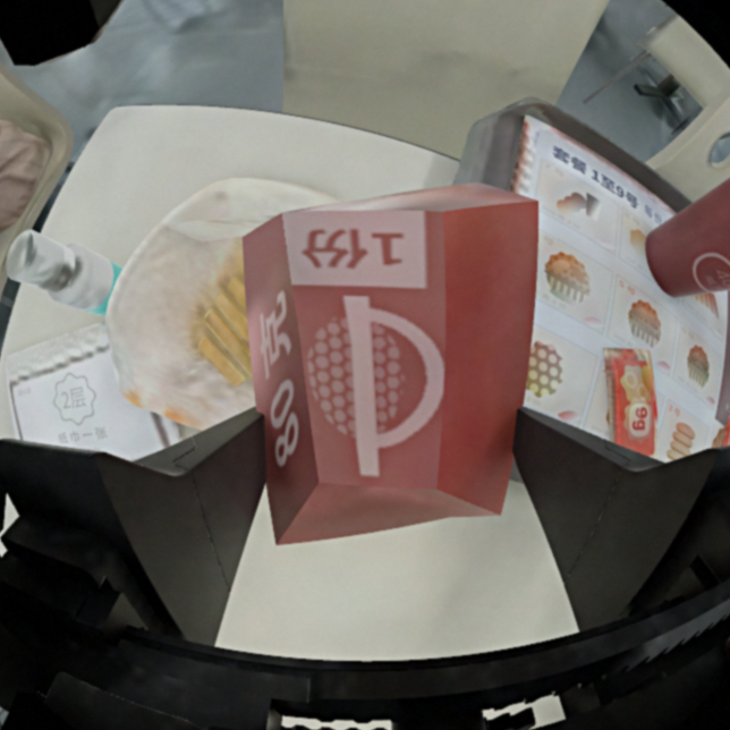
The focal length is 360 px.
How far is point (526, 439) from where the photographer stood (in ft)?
0.319

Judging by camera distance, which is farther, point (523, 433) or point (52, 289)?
point (52, 289)

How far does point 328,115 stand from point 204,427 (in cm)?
54.8

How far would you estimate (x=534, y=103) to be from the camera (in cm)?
22.1

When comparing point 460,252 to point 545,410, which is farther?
point 545,410

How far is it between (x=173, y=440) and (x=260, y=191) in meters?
0.167

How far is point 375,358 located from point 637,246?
0.288m

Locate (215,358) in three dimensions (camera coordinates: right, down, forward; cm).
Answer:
(-7.8, -0.4, 17.8)

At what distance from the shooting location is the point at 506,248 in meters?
0.096

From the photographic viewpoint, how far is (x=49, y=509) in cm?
3.8

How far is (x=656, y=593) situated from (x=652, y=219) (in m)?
0.329

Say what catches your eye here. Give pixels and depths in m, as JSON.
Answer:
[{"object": "red paper cup", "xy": [715, 261], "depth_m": 0.158}, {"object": "red food box", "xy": [359, 296], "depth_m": 0.083}, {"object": "small red packet", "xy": [628, 401], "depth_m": 0.213}, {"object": "dark tray", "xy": [485, 147], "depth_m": 0.217}, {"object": "fry", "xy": [214, 319], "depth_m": 0.179}, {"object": "crumpled pinkish-brown cloth", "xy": [7, 180], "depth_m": 0.427}]

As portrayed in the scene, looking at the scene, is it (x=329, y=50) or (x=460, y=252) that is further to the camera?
(x=329, y=50)

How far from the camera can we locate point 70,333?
0.690 feet

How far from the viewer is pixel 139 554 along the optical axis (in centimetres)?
4.1

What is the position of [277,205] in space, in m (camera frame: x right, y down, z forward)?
(-0.052, -0.096, 0.198)

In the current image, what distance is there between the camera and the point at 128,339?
0.511ft

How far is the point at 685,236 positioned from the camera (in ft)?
0.588
